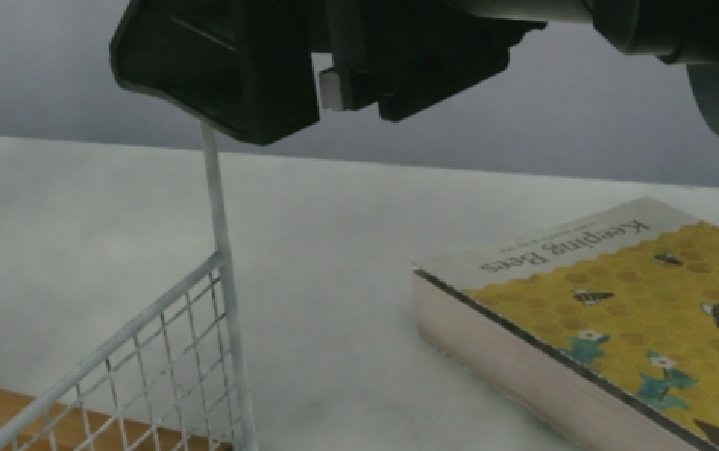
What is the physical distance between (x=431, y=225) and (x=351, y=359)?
0.396 feet

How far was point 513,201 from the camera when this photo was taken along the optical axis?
620mm

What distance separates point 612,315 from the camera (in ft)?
1.518

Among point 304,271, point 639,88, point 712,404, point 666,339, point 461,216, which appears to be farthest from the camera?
point 639,88

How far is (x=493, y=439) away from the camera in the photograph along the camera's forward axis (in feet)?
1.459

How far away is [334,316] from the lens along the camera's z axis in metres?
0.527

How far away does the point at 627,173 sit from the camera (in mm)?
700

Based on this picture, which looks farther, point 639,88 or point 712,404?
point 639,88

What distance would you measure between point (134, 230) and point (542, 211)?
0.191 metres

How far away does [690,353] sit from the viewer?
0.437 metres

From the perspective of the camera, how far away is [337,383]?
1.581 ft

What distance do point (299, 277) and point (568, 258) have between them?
0.392ft

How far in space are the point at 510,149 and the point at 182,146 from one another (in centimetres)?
19.6

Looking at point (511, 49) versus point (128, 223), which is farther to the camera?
point (511, 49)

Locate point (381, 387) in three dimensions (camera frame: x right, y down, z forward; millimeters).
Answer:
(8, 60, 477)

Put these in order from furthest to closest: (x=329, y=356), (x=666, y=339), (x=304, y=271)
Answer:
(x=304, y=271) > (x=329, y=356) > (x=666, y=339)

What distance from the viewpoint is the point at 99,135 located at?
0.784m

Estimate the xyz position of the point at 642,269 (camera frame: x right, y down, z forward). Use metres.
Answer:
(0.109, 0.017, 0.498)

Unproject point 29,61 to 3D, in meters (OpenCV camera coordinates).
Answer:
(-0.196, -0.097, 0.775)

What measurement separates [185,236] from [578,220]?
0.182 m

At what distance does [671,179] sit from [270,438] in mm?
327

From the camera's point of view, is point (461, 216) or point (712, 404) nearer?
point (712, 404)

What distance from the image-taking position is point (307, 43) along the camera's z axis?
30.6cm
